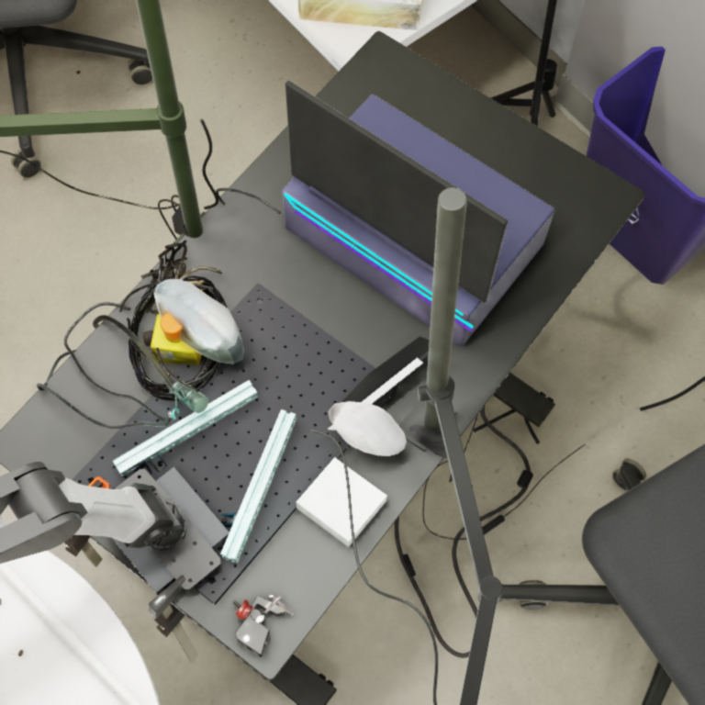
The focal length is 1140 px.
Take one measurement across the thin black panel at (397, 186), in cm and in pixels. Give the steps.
True size ≈ 27.5 cm
Endpoints: (343, 268), (434, 133)
Apparent size = √((434 - 343)² + (268 - 133)²) = 163 px
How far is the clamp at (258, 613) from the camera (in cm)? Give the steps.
True size ≈ 8.6 cm
Endpoints: (238, 641), (273, 594)
Apparent size = √((273 - 238)² + (641 - 594)²) = 59 px
Distance = focal length × true size / apparent size = 1140 × 8.6 / 59 = 166.2 cm
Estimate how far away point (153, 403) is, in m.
1.85
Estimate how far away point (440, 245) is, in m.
1.26
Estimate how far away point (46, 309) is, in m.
2.82
